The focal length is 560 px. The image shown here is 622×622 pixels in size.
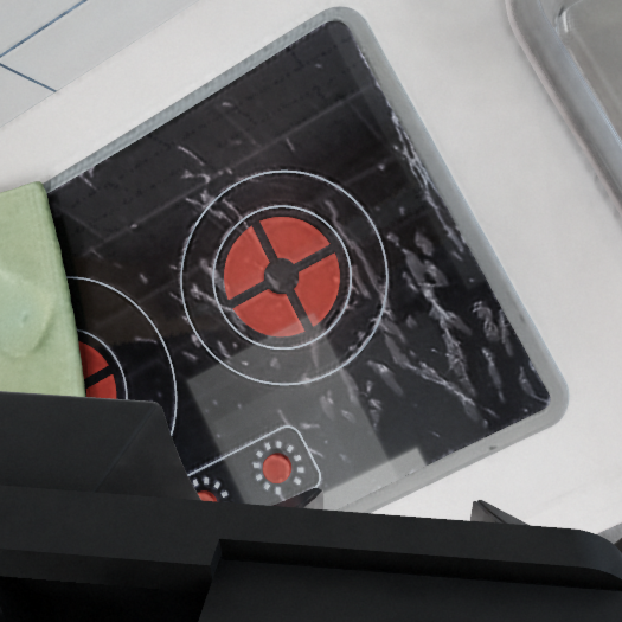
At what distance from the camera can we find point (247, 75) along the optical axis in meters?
0.242

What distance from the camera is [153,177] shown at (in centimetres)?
25.6

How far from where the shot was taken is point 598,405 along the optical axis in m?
0.211

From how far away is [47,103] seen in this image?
0.901 ft

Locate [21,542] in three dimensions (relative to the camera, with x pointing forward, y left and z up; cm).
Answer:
(4.2, 1.9, -1.5)

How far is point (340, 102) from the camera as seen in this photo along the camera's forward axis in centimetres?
23.1

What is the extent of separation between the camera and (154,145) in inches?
10.07

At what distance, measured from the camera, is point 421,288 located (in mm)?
225

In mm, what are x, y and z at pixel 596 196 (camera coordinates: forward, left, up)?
(207, -116, 47)

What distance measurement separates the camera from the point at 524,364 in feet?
0.705

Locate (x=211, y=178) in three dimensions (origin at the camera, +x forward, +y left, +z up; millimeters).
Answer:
(249, 39, 60)

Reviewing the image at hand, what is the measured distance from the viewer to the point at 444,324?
0.223 meters
